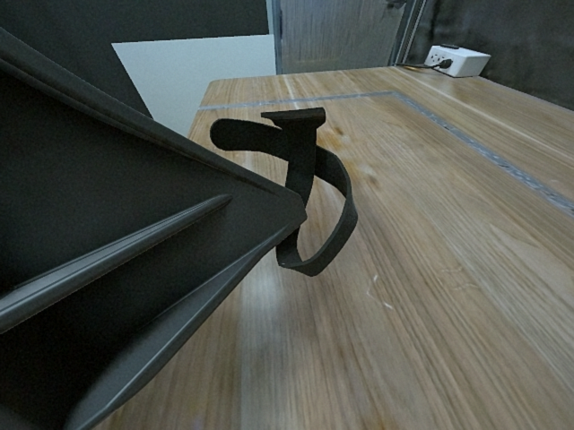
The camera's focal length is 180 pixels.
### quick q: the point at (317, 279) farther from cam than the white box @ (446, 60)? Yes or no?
No

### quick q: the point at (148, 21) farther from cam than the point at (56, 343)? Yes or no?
Yes

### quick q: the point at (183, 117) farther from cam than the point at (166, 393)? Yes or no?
Yes

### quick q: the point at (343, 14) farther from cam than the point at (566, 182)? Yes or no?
Yes

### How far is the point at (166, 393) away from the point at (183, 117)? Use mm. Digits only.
1969

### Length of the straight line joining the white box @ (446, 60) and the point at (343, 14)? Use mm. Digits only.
1339

